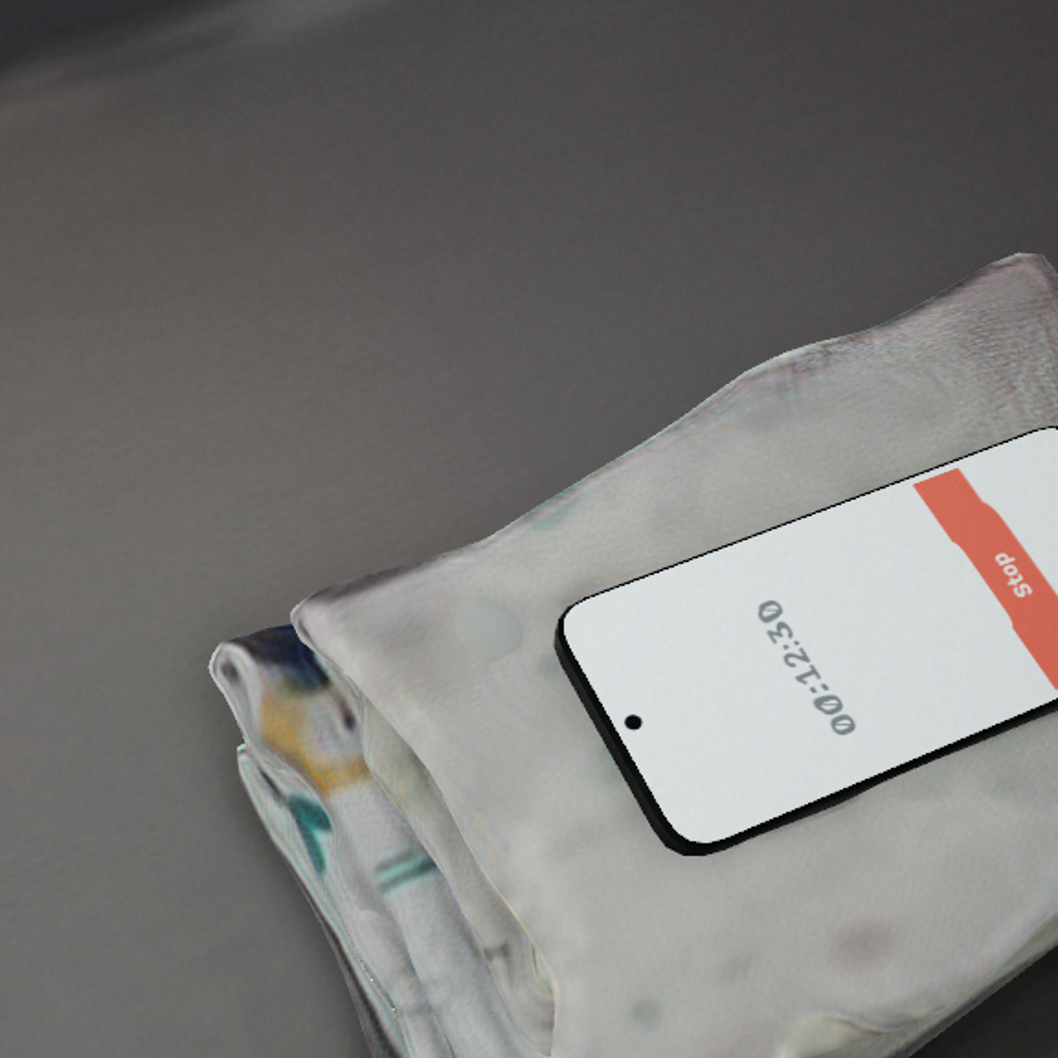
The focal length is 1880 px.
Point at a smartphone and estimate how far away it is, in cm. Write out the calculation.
Position in the image: (776, 649)
Endpoints: (798, 518), (895, 776)
Size in pixels = √((895 − 798)² + (776 − 518)²) = 276 px
True size ≈ 7.1 cm
Depth = focal length × true size / size in pixels = 1880 × 7.1 / 276 = 48.4 cm
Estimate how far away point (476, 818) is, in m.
0.439
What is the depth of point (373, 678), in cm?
45.2
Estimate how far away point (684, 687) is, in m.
0.447
